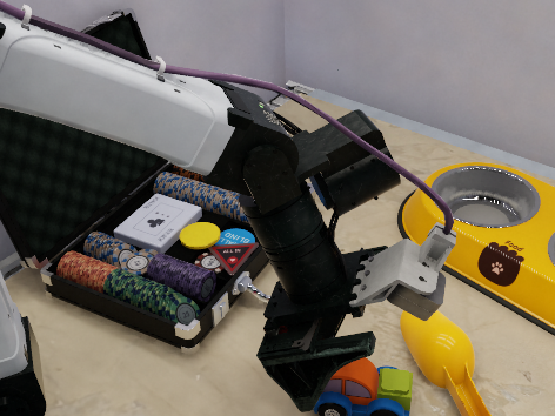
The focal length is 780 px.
the silver metal bowl seen at column 477, row 192 distance to camera ... 41.0 inches
sensor-to-yellow scoop seen at column 445, row 356 distance ... 30.7 inches
depth of the white card deck seen at column 142, row 233 ... 37.6 inches
sensor-to-point at column 248, row 297 distance ... 35.7 inches
the point at column 234, row 248 depth estimate ... 37.0 inches
true distance the silver metal bowl seen at column 477, row 192 to the yellow scoop seen at column 445, row 356 ... 12.9 inches
